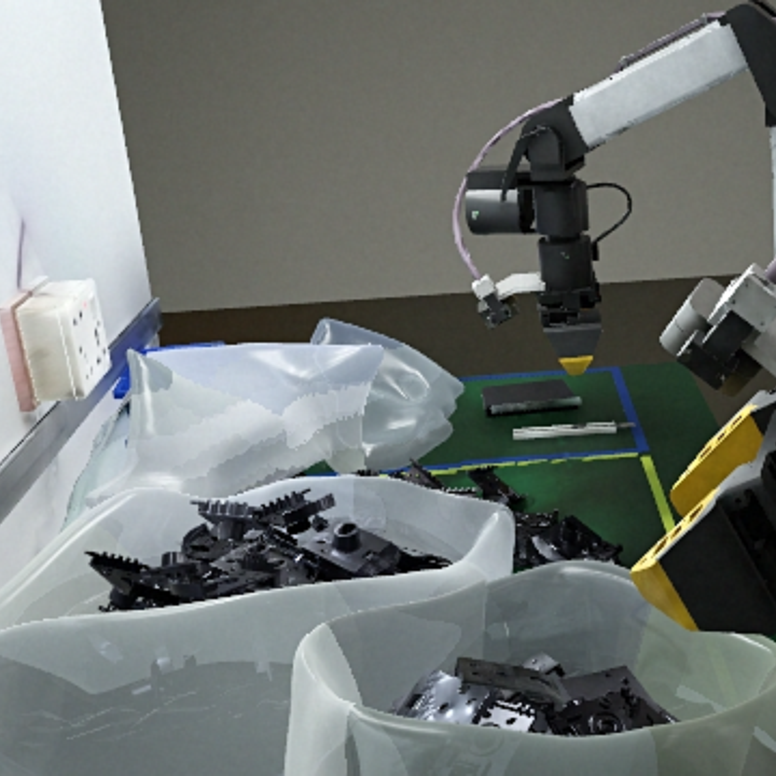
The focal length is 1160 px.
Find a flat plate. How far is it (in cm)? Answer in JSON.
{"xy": [531, 684], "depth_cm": 59.2}
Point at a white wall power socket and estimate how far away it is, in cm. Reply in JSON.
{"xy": [63, 358], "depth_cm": 99.1}
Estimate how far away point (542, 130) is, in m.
1.150
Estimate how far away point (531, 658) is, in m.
0.662
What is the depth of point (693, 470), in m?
0.566
